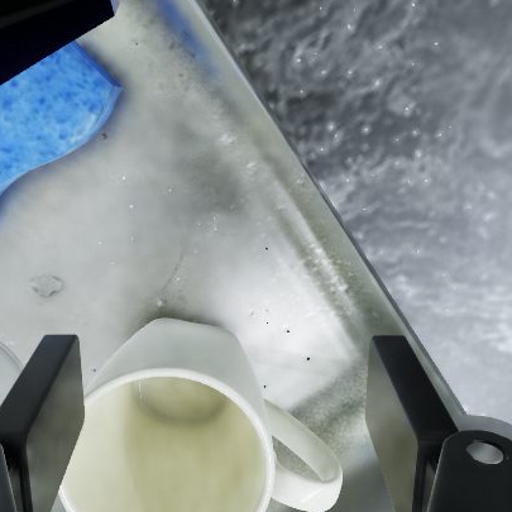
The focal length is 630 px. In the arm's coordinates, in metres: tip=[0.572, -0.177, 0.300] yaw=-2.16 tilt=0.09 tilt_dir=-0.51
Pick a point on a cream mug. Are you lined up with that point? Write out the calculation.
Cream mug: pixel (151, 494)
Where the gripper would land: (230, 208)
Error right in the picture ≈ -0.040 m
Error up in the picture ≈ -0.131 m
Picture right, in the arm's axes = (cos(yaw), sin(yaw)) = (cos(-2.16), sin(-2.16)) = (-0.556, -0.831)
Picture up, in the arm's axes = (-sin(yaw), cos(yaw)) = (0.831, -0.556)
Move = error right × picture right + error up × picture up = -0.040 × (-0.556, -0.831) + (-0.131) × (0.831, -0.556) = (-0.087, 0.106) m
New position = tip + move = (0.572, -0.177) + (-0.087, 0.106) = (0.485, -0.071) m
Distance to move = √((-0.087)² + 0.106²) = 0.137 m
Lined up (within 0.02 m)? 0.137 ≥ 0.02, so no
